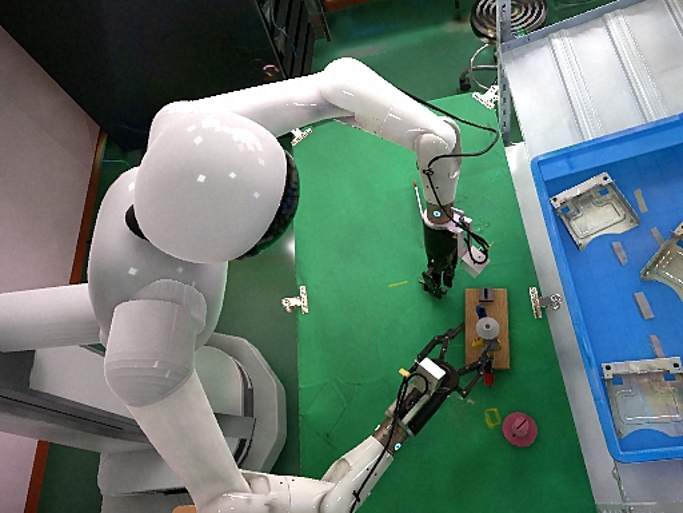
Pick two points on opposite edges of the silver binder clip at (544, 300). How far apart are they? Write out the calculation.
True size ≈ 6.4 cm
Edge pixels: (532, 303), (561, 298)
Size in pixels = √((561 − 532)² + (303 − 298)²) = 29 px
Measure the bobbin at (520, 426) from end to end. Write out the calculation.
True size ≈ 6.9 cm
Edge pixels: (520, 413), (520, 447)
Size in pixels = 447 − 413 = 34 px
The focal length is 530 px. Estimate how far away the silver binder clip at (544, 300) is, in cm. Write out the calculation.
Distance = focal length × true size / size in pixels = 530 × 6.4 / 29 = 117.0 cm
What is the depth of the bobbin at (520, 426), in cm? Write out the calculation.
Distance = focal length × true size / size in pixels = 530 × 6.9 / 34 = 107.6 cm
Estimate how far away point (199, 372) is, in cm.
195.4
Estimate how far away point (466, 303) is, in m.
1.26
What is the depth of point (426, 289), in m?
1.29
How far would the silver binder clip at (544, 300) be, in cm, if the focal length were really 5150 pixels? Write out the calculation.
Distance = focal length × true size / size in pixels = 5150 × 6.4 / 29 = 1136.6 cm
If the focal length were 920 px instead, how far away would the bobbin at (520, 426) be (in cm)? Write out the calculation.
Distance = focal length × true size / size in pixels = 920 × 6.9 / 34 = 186.7 cm
